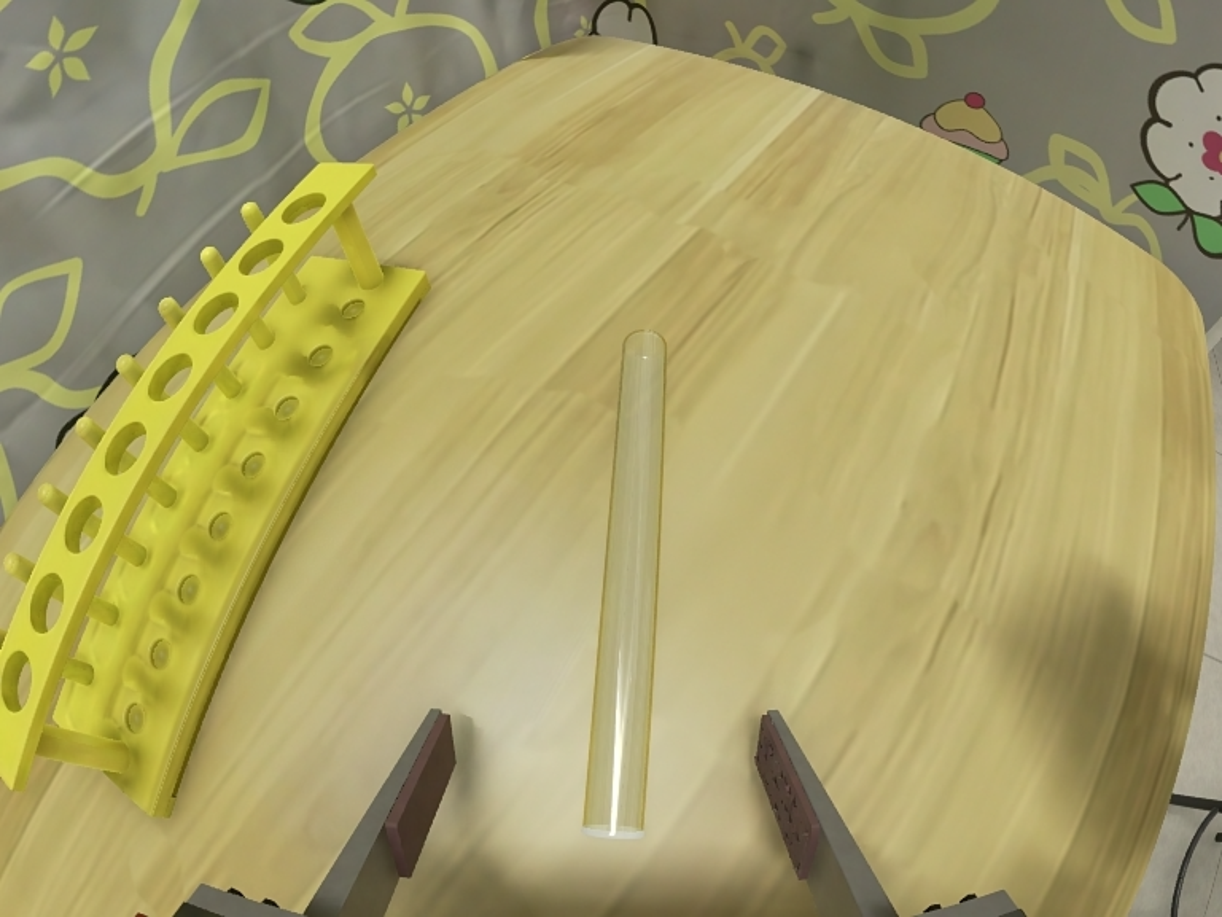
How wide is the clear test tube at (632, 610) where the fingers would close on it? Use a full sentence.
A gripper closing on the clear test tube at (632, 610) needs an opening of about 0.019 metres.
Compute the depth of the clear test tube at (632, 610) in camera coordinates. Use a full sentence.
The clear test tube at (632, 610) is at a depth of 0.191 metres.
